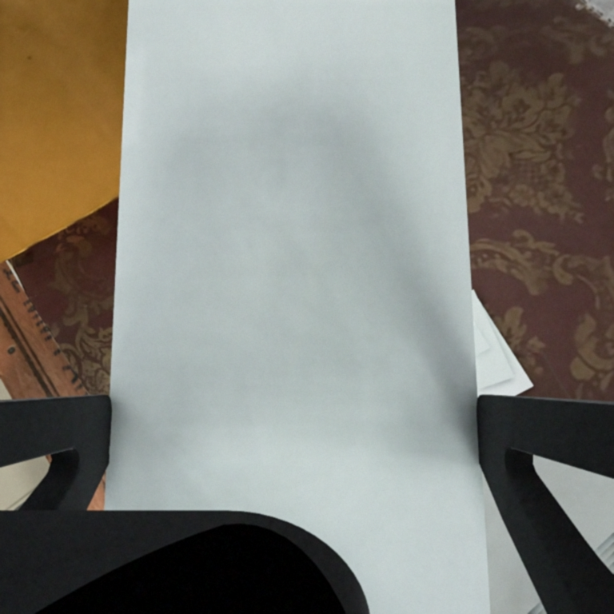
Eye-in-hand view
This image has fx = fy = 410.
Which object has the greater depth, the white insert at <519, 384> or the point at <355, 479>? The white insert at <519, 384>
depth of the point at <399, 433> Approximately 3.7 inches
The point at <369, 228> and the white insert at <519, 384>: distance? Approximately 13.0 inches
